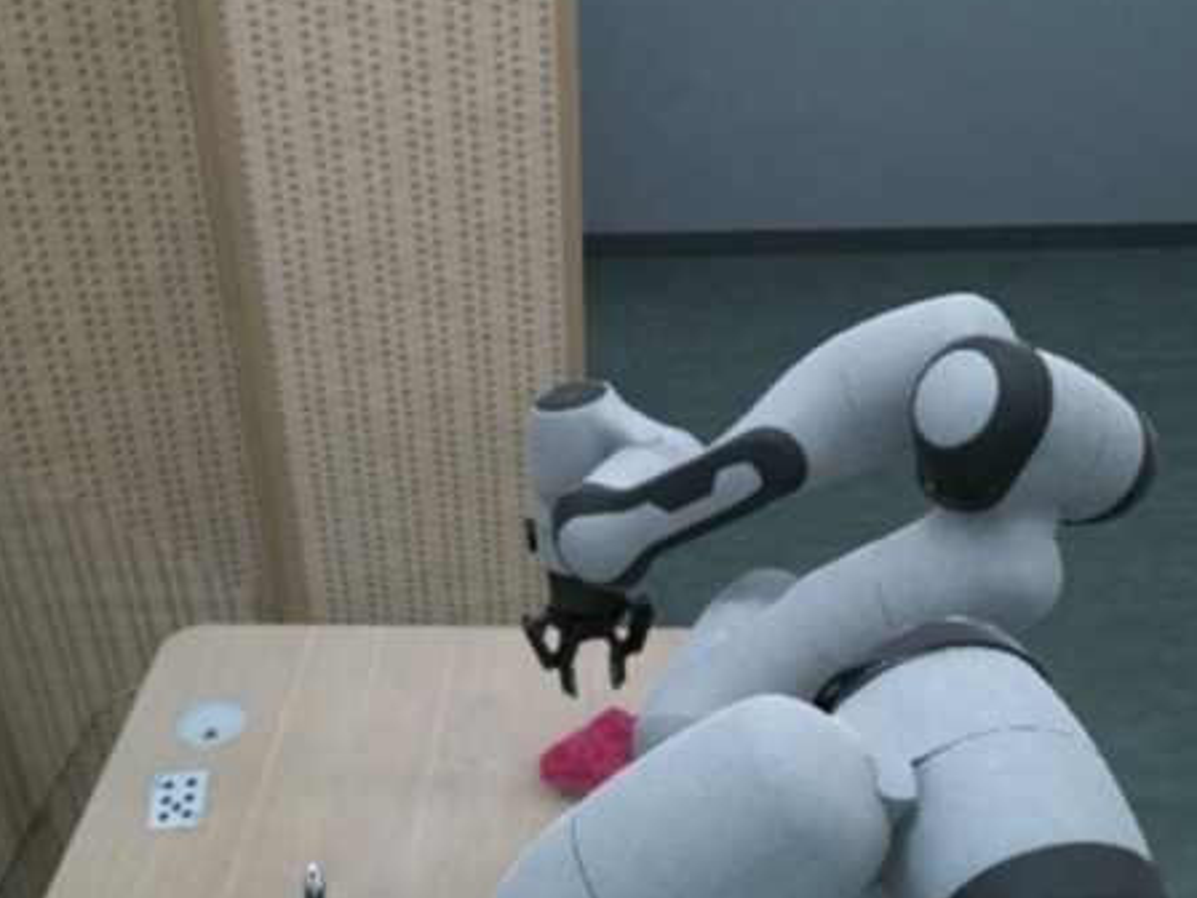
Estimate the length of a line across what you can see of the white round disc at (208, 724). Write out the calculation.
True span ~ 7.7 cm
Endpoints: (179, 724), (245, 724)
Apparent span = 245 - 179 = 66 px
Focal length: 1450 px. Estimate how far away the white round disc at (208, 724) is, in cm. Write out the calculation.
Depth = focal length * true span / apparent span = 1450 * 7.7 / 66 = 169.2 cm
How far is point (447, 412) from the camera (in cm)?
225.2
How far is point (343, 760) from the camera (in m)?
1.659
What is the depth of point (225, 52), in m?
1.914
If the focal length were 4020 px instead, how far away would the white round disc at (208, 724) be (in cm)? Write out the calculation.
Depth = focal length * true span / apparent span = 4020 * 7.7 / 66 = 469.0 cm
